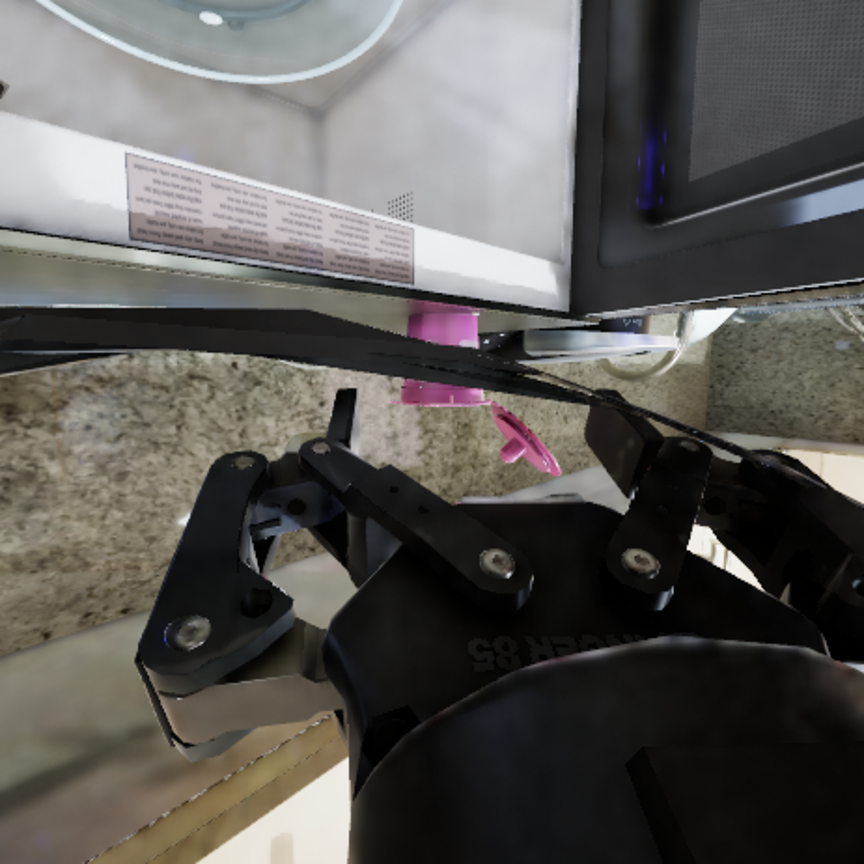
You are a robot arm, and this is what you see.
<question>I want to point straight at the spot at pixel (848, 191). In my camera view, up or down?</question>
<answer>up</answer>
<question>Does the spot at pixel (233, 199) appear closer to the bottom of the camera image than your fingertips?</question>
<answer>no</answer>
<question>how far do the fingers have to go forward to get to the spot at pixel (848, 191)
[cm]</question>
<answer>about 0.8 cm</answer>
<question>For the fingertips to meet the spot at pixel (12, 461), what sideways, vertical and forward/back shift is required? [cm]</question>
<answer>36.7 cm to the left, 15.0 cm down, 18.6 cm forward</answer>
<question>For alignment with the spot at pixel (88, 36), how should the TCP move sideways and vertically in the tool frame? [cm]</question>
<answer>25.6 cm to the left, 16.7 cm up</answer>
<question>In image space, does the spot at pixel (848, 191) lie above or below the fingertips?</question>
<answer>above</answer>
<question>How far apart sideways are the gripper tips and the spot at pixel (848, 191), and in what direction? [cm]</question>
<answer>12.6 cm to the right</answer>
